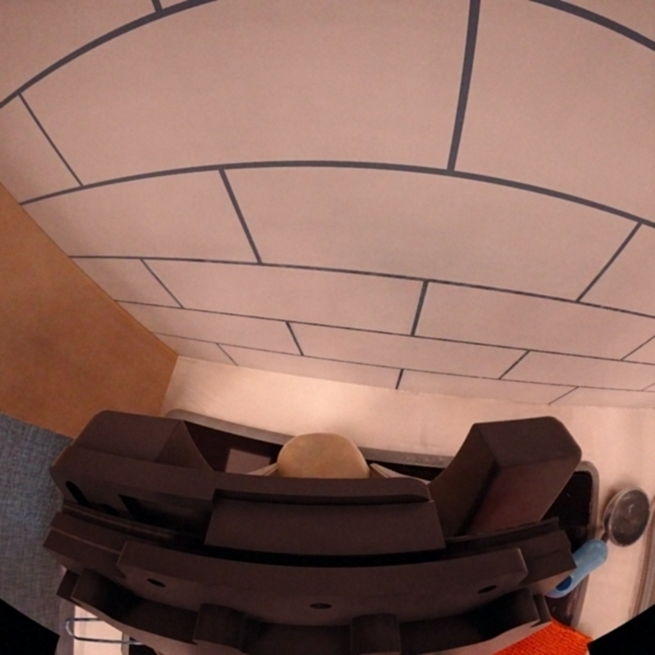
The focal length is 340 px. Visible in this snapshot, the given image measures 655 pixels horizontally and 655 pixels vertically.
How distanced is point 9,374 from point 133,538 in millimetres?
112

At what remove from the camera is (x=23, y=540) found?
0.159 m

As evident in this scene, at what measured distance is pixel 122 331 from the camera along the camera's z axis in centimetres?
15.8

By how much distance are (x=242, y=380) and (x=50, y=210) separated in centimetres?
14.6

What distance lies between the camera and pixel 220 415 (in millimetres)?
194

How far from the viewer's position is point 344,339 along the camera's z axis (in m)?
0.140

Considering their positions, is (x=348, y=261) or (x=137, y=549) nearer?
(x=137, y=549)

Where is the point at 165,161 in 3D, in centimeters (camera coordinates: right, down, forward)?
(-3.8, -3.9, 6.6)

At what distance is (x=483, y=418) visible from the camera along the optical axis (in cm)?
17.6

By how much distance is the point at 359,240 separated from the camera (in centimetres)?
8.3

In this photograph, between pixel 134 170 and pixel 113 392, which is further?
pixel 113 392

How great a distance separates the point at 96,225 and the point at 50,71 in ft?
0.195

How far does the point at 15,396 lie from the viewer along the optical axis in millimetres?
93

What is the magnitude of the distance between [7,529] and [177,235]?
0.951 feet

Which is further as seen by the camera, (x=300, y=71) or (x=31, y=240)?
(x=31, y=240)

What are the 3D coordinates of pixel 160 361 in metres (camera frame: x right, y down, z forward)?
(-0.106, 0.021, 0.195)

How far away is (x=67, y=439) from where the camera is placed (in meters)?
0.229

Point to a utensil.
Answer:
(633, 519)
